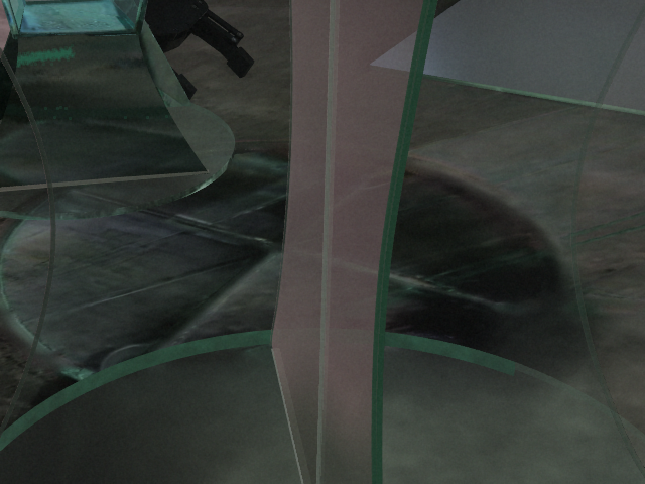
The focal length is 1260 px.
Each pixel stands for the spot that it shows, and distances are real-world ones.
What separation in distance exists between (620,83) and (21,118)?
507 mm

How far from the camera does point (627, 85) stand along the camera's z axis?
1.054m

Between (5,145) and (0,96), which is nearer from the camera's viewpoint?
(5,145)

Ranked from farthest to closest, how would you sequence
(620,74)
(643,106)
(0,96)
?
1. (620,74)
2. (643,106)
3. (0,96)

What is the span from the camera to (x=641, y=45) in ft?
3.774

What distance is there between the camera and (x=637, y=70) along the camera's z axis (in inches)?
42.90

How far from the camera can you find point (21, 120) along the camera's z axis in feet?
2.698

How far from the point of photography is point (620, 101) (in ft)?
3.345

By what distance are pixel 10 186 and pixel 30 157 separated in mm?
24

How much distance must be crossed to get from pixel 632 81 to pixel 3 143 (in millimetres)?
532

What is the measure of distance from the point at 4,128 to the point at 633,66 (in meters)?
0.558

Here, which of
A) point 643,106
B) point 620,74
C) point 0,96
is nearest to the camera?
point 0,96

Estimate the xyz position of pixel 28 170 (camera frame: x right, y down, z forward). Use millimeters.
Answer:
(-195, -47, 836)

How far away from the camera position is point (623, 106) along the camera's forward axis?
39.74 inches

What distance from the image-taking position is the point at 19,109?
0.819 m

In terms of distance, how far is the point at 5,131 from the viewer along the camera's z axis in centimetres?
82.3

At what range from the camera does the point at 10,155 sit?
0.829 meters

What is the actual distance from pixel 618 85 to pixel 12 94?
50.8 centimetres

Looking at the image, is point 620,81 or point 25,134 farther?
point 620,81

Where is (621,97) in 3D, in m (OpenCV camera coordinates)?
(0.243, -0.118, 1.028)

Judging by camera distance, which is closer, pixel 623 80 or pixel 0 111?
pixel 0 111

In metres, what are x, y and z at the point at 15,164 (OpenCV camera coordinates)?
(-0.202, -0.051, 0.832)
